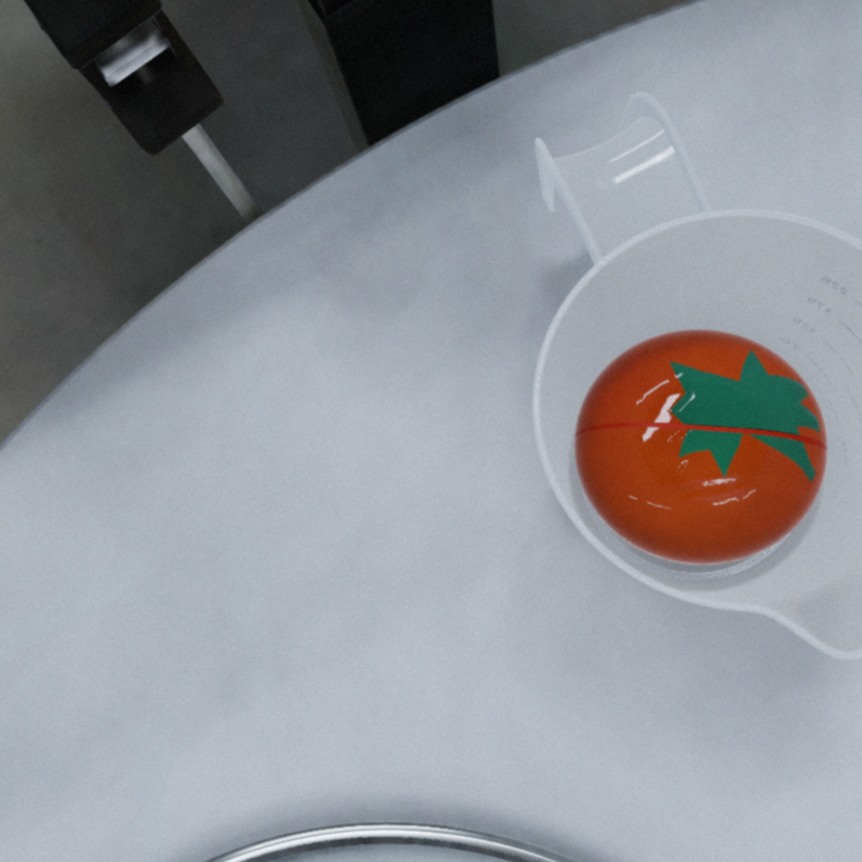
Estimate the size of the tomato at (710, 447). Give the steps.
Physical span: about 5.9 cm
Opposite edges: (573, 447), (827, 447)
Span in pixels = 827 - 573 = 254 px
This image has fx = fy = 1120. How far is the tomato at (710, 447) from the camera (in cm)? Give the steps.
Distance from the camera = focal length * physical span / span in pixels = 1120 * 5.9 / 254 = 26.0 cm
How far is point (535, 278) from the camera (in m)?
0.327
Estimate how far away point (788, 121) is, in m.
0.322
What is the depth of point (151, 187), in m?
1.179
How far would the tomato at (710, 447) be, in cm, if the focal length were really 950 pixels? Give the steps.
Distance from the camera = focal length * physical span / span in pixels = 950 * 5.9 / 254 = 22.1 cm
